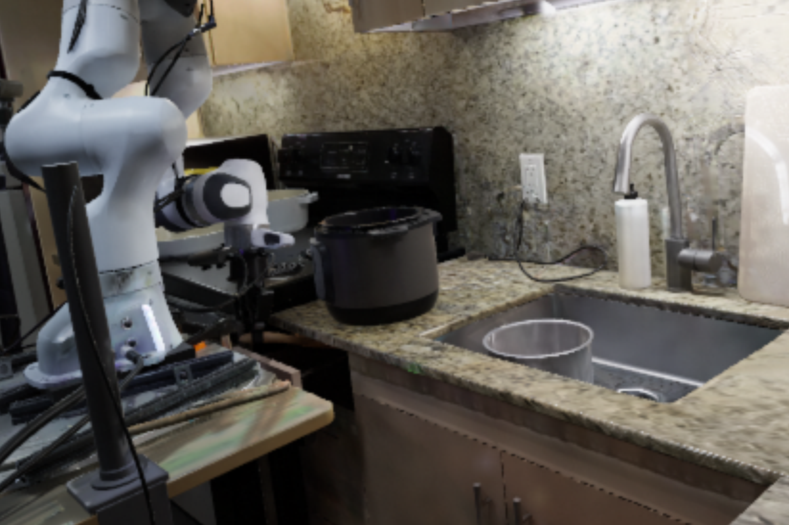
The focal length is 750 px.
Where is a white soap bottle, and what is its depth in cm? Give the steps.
Pixel: (634, 228)
Edge pixels: (630, 199), (635, 291)
Span in pixels = √((635 - 630)² + (291 - 199)²) = 92 px
Physical span ≈ 18.3 cm
Distance from the camera = focal length · physical span / span in pixels = 750 · 18.3 / 92 = 149.2 cm
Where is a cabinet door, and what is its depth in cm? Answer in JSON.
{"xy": [422, 514], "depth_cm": 134.3}
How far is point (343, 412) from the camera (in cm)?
148.8
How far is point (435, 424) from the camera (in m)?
1.26
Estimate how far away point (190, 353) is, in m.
1.14
